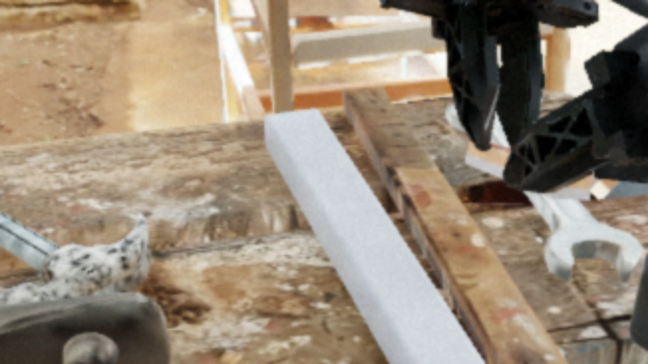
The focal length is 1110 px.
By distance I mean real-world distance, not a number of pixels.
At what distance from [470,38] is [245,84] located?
1558 millimetres

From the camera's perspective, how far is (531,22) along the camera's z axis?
21.60 inches

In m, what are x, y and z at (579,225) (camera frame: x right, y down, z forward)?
(0.147, 0.025, 0.635)

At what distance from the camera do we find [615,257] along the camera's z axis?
0.614 m

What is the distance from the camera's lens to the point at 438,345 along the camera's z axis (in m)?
0.510

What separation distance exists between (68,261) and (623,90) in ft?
1.033

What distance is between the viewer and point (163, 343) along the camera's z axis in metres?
0.504

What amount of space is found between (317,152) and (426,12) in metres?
0.162

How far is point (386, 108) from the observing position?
793mm

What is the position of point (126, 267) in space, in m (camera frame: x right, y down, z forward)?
(-0.106, 0.046, 0.600)

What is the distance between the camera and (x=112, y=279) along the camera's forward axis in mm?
594

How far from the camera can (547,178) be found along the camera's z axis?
0.444 meters

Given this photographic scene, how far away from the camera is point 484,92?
52.1 cm
